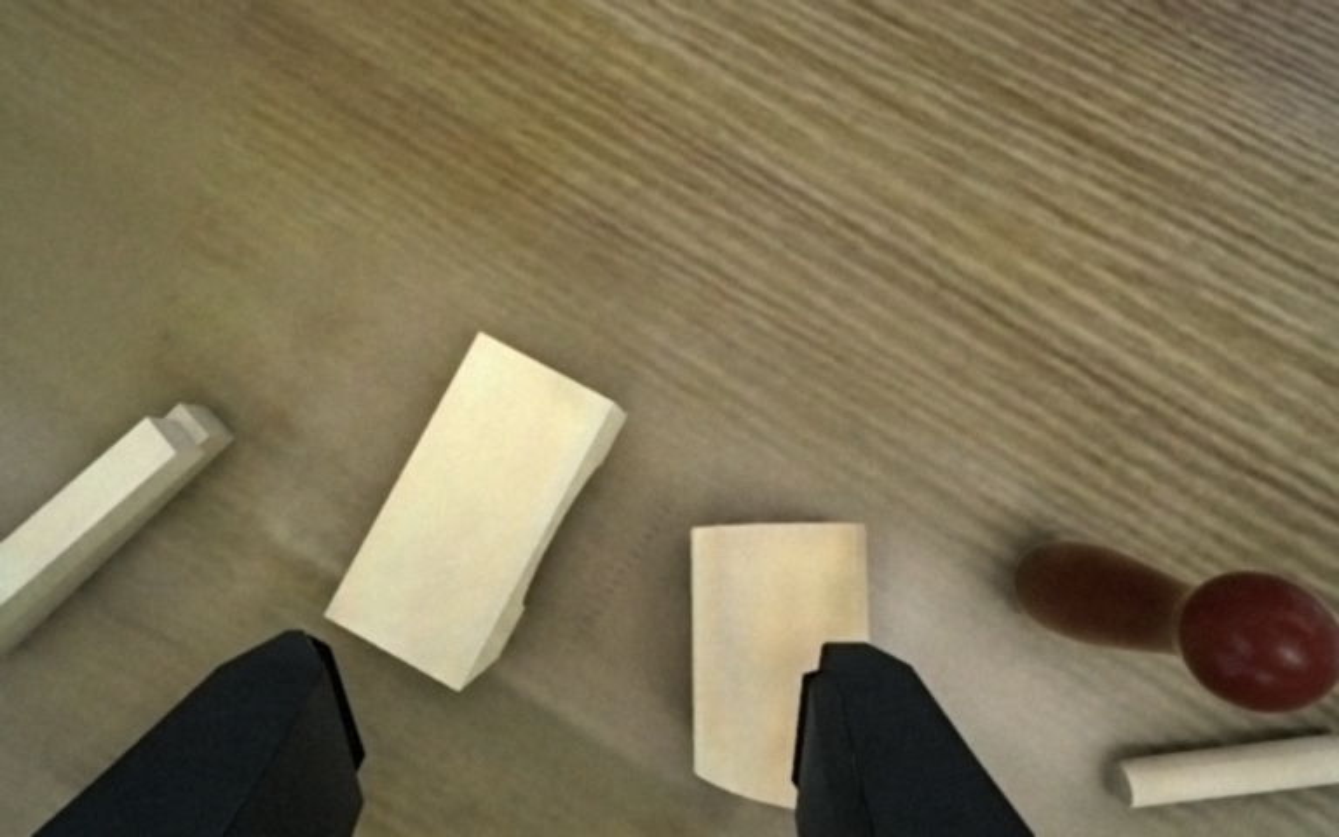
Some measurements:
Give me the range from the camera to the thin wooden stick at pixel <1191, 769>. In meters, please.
0.158 m.
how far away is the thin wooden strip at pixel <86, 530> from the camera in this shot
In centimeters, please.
15.9 cm.
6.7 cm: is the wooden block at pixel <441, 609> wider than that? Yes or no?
No.
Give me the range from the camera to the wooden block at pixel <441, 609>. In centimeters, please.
14.6 cm.
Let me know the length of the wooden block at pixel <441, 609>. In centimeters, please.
6.0 cm.
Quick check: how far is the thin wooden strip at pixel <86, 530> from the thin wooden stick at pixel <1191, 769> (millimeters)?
225 mm.
